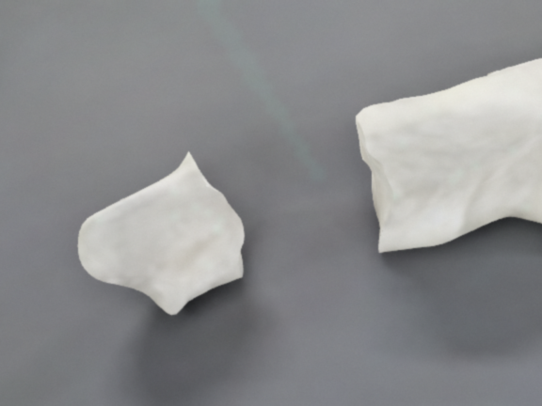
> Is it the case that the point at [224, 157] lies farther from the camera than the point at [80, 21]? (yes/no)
No.
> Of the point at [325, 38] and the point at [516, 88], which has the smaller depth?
point at [516, 88]
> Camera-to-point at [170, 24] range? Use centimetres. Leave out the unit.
23.0
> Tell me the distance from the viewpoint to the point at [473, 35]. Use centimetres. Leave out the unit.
19.7
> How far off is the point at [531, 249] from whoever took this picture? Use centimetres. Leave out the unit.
15.6
